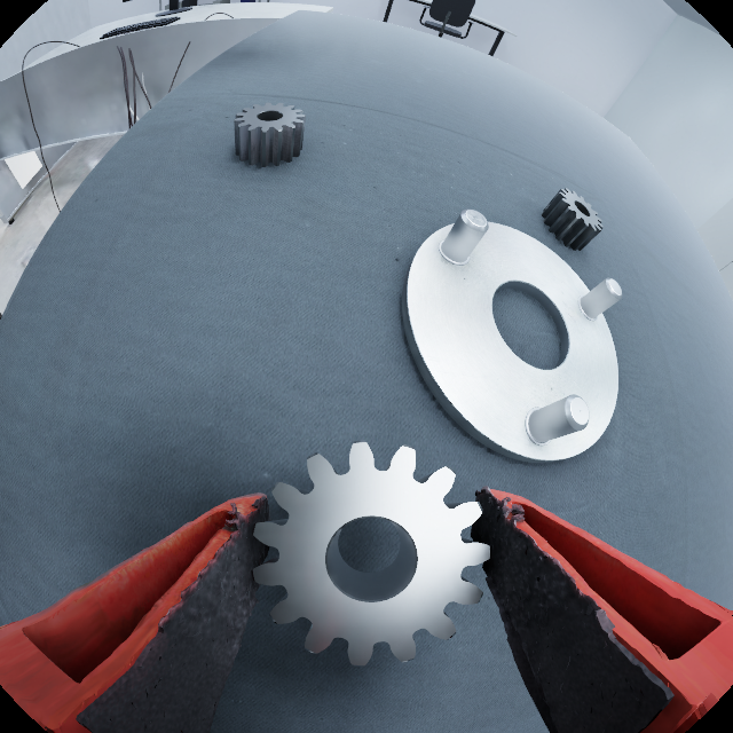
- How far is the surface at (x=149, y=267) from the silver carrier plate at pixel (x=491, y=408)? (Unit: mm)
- 165 mm
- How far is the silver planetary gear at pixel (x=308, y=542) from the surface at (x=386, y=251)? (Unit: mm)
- 140 mm
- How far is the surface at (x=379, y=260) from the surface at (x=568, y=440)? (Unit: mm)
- 124 mm
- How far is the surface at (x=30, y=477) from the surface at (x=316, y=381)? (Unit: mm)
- 133 mm
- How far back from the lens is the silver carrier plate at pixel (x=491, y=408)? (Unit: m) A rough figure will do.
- 0.13 m
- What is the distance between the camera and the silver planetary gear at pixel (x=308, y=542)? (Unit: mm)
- 51 mm
